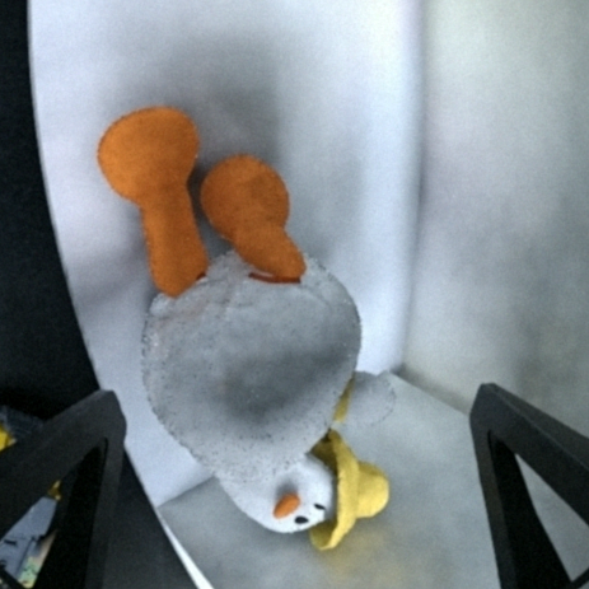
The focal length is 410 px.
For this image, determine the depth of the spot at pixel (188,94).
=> 13.0 centimetres
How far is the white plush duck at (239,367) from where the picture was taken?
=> 10.6 centimetres
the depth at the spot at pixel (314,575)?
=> 15.2 centimetres
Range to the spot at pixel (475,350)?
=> 24.3 centimetres
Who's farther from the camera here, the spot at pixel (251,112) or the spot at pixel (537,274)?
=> the spot at pixel (537,274)
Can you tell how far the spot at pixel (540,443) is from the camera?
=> 6.5 centimetres
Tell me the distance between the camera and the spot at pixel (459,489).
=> 18.9 centimetres
